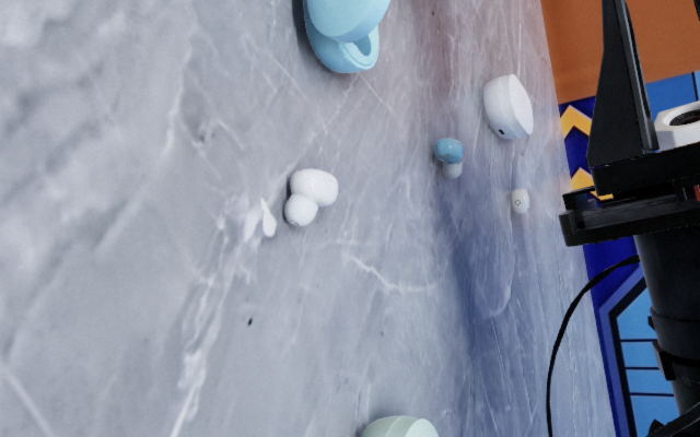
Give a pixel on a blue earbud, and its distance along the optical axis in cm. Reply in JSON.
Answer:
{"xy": [445, 145], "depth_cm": 31.9}

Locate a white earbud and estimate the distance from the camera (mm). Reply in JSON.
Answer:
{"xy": [517, 203], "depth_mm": 434}

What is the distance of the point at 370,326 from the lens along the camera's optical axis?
0.244 m

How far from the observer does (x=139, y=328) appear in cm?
14.8

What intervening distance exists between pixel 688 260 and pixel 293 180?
14.7cm

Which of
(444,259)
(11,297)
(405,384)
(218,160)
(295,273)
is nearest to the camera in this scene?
(11,297)

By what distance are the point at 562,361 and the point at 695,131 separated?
0.304 meters

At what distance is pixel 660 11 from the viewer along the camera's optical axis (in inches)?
24.93

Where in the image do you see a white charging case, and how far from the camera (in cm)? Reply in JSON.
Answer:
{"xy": [499, 94], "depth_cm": 40.1}

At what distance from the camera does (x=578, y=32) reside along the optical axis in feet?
2.238

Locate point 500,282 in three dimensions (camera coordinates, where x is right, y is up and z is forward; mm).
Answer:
(112, -48, 395)

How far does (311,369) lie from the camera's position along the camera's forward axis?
0.676ft

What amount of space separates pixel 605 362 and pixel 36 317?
0.746 m

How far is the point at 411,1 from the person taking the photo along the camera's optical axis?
0.332 m

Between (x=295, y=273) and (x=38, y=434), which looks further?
(x=295, y=273)

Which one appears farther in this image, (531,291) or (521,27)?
(521,27)

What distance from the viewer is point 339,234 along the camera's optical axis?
9.21 inches

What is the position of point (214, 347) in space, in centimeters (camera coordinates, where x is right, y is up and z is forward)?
(-4.3, -4.1, 16.9)

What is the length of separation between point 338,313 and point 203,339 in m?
0.072

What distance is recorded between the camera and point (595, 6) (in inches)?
26.30
